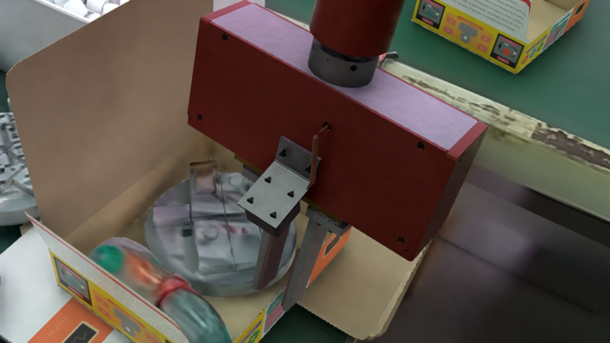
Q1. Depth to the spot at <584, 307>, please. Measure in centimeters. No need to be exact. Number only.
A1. 151

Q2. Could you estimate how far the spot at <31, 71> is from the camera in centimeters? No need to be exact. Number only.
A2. 39

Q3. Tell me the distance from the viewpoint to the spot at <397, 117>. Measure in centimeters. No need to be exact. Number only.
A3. 35

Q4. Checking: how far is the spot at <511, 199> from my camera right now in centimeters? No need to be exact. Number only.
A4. 79

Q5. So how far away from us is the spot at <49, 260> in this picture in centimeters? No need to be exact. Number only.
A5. 53

